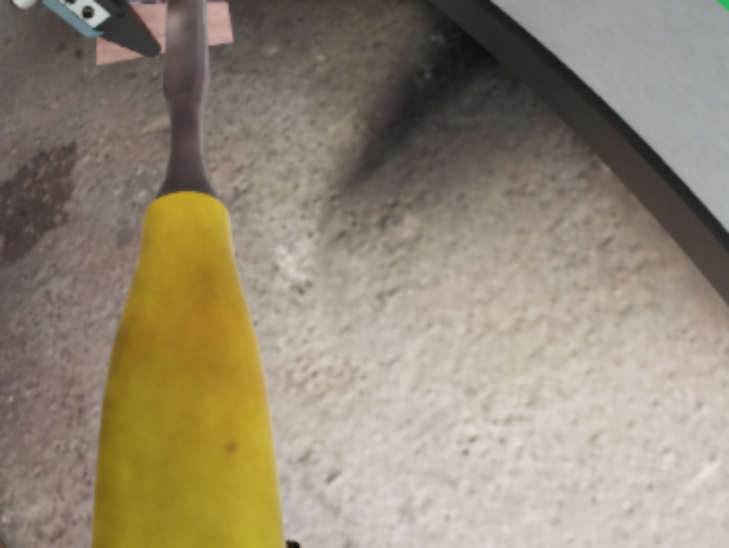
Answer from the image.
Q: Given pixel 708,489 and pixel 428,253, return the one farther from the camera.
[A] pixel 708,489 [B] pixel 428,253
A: B
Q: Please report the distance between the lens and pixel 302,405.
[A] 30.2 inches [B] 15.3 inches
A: B
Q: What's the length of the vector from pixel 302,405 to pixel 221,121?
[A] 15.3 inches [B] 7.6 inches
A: B
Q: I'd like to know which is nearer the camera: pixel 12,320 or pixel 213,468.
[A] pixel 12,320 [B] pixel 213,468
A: B
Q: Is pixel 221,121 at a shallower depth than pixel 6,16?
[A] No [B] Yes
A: B
